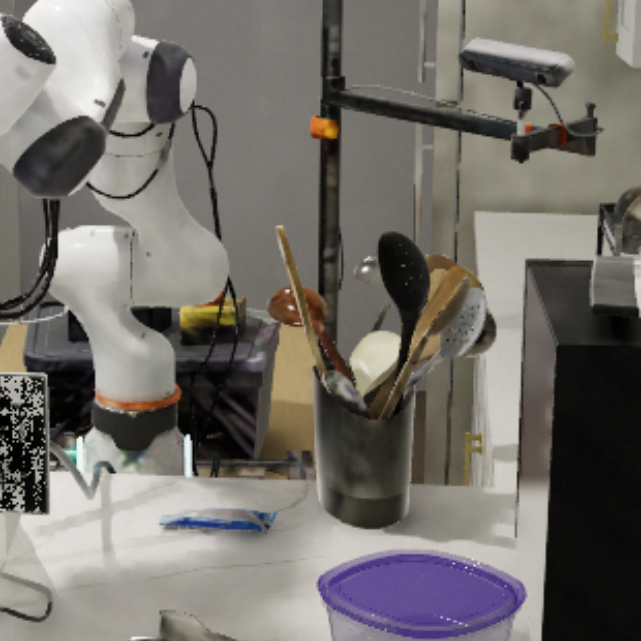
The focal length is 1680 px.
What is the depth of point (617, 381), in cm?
140.2
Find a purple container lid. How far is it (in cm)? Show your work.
Pixel: (420, 584)
Edge pixels: (321, 594), (527, 594)
Span in pixels = 527 - 321 = 206 px
Real span ~ 19.3 cm
Distance = focal length * real span / span in pixels = 1680 * 19.3 / 206 = 157.4 cm
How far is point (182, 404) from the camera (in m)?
2.534
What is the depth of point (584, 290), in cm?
160.8
